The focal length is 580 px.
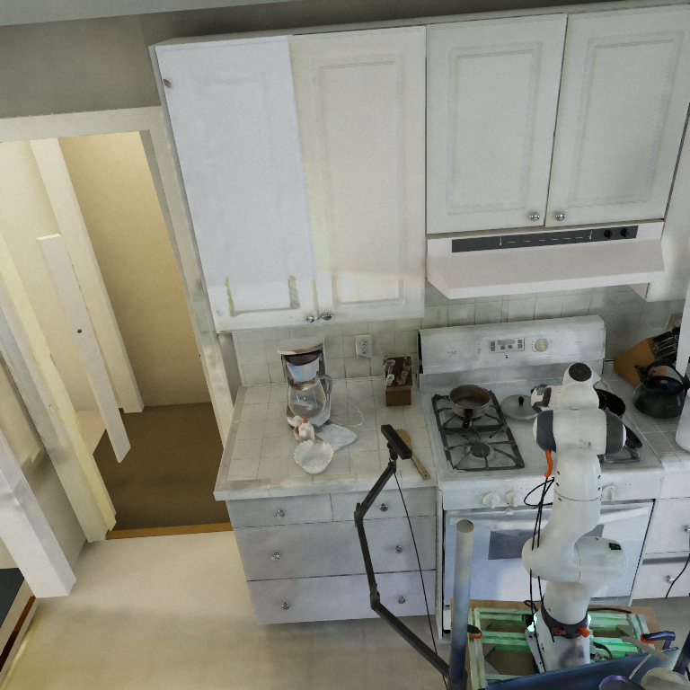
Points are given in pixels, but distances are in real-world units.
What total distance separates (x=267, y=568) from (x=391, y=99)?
1747mm

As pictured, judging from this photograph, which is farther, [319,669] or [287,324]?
[319,669]

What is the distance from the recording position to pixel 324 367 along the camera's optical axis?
2235 mm

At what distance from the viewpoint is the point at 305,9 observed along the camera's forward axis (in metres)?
1.802

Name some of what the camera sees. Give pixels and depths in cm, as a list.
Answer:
- counter drawer (256, 556): 222.8 cm
- coffee jug (310, 397): 220.2 cm
- cupboard door (349, 226): 185.7 cm

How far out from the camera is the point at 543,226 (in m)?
1.887

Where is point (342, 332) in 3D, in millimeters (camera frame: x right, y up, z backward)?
(-9, 51, -2422)

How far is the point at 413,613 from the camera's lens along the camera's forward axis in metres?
2.428

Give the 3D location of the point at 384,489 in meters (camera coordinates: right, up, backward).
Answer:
(0.141, -0.509, -2.043)

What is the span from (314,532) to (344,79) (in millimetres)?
1545

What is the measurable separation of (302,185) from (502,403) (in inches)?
46.12

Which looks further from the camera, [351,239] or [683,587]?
[683,587]

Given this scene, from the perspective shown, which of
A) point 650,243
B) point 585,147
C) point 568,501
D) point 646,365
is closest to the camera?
point 568,501

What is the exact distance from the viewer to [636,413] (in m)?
2.206

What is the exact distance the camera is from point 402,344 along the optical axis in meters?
2.458

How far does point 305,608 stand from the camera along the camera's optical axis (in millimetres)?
2402

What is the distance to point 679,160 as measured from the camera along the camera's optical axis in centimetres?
176.3

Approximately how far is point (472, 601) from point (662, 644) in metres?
0.538
